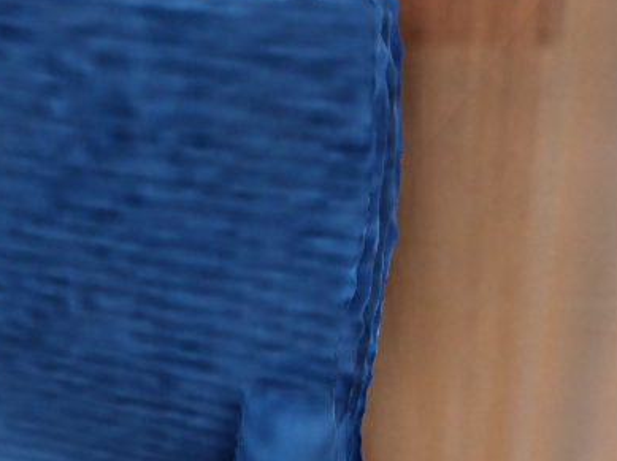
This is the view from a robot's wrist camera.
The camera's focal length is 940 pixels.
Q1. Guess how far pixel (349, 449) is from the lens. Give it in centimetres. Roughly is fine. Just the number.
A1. 8

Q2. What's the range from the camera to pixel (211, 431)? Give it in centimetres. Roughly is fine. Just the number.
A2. 8

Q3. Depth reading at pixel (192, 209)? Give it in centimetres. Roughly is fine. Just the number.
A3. 7

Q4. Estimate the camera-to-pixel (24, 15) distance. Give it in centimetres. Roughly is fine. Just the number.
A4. 7

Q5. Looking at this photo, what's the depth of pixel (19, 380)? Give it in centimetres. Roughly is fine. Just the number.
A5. 8

